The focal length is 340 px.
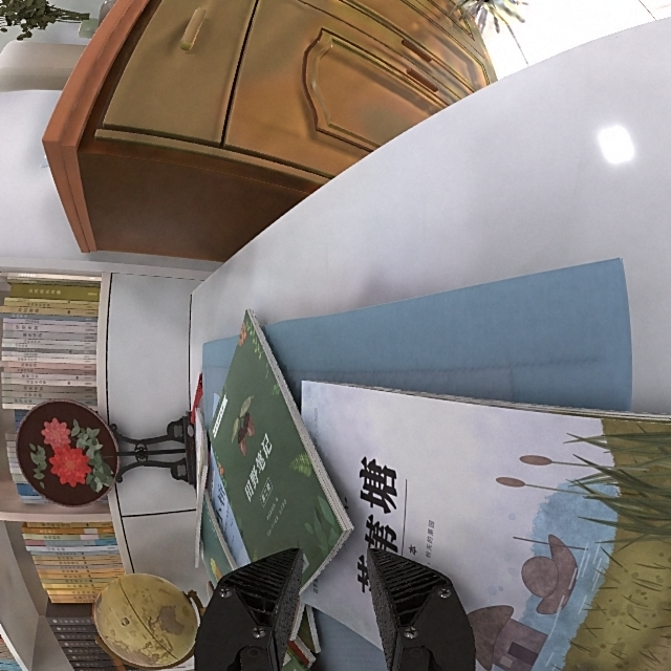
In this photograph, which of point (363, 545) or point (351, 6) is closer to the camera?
point (363, 545)

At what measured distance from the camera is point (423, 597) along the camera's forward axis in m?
0.093

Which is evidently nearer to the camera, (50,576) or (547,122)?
(547,122)

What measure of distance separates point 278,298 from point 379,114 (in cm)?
35.8

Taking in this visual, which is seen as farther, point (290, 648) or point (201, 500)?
point (201, 500)

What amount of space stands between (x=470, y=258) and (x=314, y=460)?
12.8 cm

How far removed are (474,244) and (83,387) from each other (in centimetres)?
69.8

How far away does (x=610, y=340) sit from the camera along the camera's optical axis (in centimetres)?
8.0

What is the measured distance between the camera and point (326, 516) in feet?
0.503

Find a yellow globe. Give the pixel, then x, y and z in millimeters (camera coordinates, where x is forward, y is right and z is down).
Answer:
[153, 632], at (343, -302, 494)

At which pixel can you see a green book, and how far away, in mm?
[262, 406], 247 mm

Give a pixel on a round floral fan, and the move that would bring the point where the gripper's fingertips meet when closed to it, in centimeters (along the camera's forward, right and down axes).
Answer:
(84, 445), offset (32.3, -45.5, 8.9)

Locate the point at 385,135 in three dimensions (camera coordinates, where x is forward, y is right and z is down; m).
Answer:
(0.439, 0.075, -0.299)

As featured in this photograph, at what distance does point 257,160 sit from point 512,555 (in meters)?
0.386

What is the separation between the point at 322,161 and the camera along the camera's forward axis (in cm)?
37.2

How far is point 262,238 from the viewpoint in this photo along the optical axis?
1.071ft

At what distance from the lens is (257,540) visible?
0.238 metres

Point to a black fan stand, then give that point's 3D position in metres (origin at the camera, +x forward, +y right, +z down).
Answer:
[185, 439], at (0.576, -0.287, 0.199)

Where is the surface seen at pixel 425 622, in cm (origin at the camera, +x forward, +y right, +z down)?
(7.8, 2.9, 9.3)

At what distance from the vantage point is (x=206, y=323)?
1.679 ft

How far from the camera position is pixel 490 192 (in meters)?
0.125
